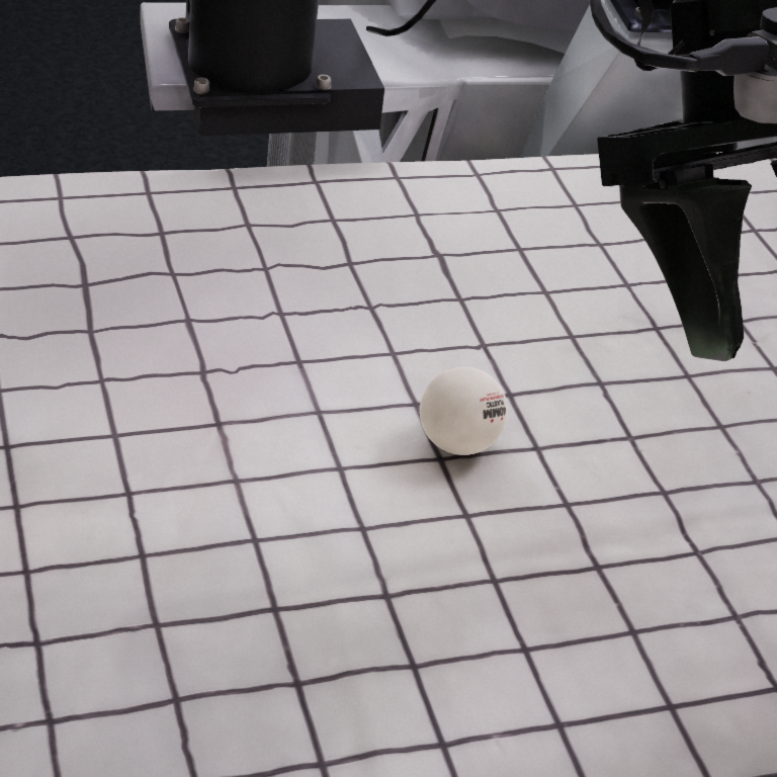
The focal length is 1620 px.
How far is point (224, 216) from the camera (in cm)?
87.8
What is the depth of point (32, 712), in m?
0.606
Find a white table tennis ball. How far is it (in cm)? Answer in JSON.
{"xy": [478, 420], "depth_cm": 71.9}
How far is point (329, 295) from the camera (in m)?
0.832
